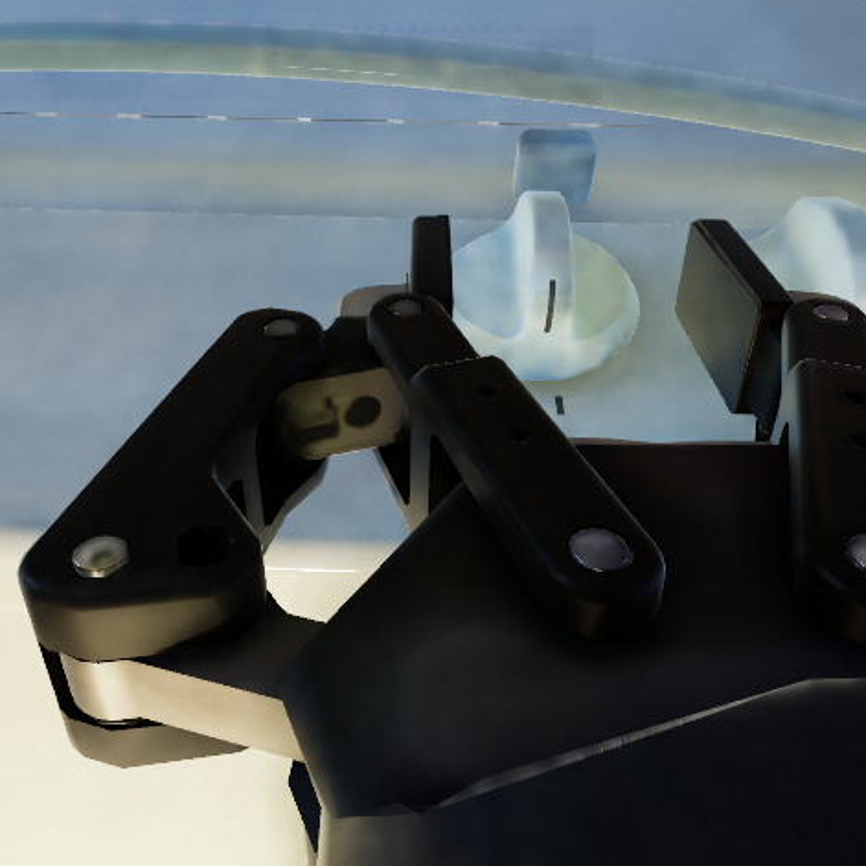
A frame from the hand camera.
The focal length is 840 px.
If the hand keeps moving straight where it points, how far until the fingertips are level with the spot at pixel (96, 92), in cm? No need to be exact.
Still 22 cm.
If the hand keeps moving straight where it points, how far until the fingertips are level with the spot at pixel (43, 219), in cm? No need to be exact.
Still 8 cm.
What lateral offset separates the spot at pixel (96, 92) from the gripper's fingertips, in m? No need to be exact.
Something like 0.17 m to the left.
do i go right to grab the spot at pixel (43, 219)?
no
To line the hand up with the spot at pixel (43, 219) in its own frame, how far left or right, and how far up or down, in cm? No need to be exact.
You'd move 15 cm to the left and 3 cm down.
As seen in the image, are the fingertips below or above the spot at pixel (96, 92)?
The fingertips appear below the spot at pixel (96, 92) in the image.
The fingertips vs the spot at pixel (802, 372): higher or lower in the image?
The fingertips are higher in the image.
